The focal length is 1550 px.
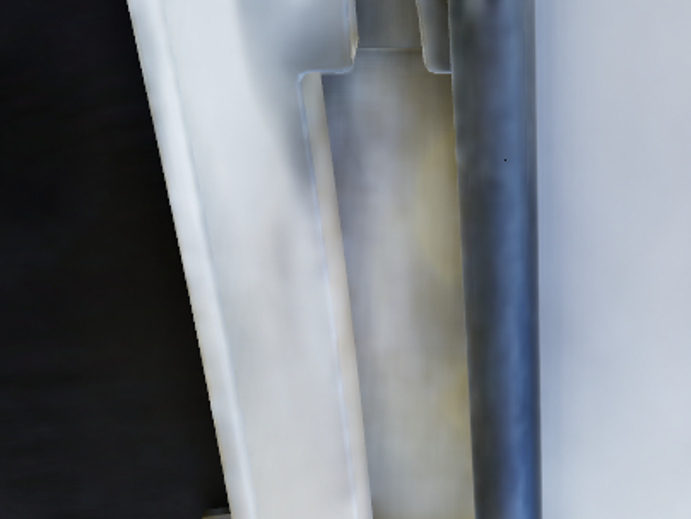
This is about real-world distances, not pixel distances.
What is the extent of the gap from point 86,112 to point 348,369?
47 mm

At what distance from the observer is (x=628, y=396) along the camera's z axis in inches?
7.84

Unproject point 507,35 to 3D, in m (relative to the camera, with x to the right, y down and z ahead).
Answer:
(0.017, -0.023, 0.159)

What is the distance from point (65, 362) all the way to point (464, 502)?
0.201ft

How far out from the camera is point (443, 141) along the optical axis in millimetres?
193

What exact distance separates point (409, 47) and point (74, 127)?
0.161 feet

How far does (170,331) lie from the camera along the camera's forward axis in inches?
8.83

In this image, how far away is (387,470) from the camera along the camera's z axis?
22.9 cm

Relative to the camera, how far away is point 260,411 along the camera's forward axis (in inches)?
8.19

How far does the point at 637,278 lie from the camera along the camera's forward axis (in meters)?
0.187

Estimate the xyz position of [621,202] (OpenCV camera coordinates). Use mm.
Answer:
(32, -7, 181)

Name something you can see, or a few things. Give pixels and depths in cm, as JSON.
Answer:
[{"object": "pen", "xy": [498, 184], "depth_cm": 17.0}]

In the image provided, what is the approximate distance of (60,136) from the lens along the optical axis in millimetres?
205

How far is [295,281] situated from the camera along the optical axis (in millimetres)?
194
